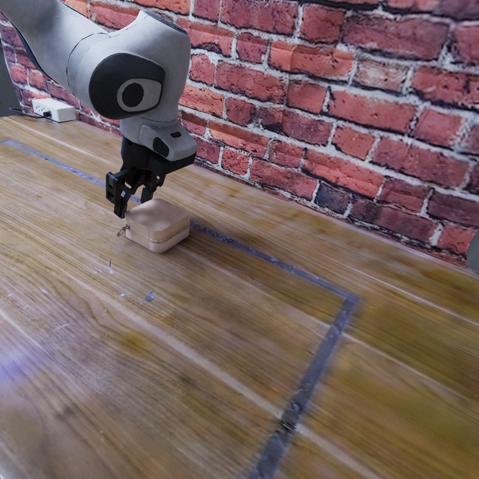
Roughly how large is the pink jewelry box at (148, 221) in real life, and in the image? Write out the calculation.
Physical span ~ 12.5 cm
Endpoints: (125, 212), (186, 237)
Apparent span = sqrt((186 - 125)**2 + (237 - 212)**2) = 66 px
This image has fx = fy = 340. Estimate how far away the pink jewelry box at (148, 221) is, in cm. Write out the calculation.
Depth = focal length * physical span / apparent span = 340 * 12.5 / 66 = 64.4 cm
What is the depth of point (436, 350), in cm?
51.5
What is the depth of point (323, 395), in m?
0.431
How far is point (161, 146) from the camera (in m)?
0.530
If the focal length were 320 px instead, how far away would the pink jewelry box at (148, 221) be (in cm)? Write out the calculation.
Depth = focal length * physical span / apparent span = 320 * 12.5 / 66 = 60.6 cm
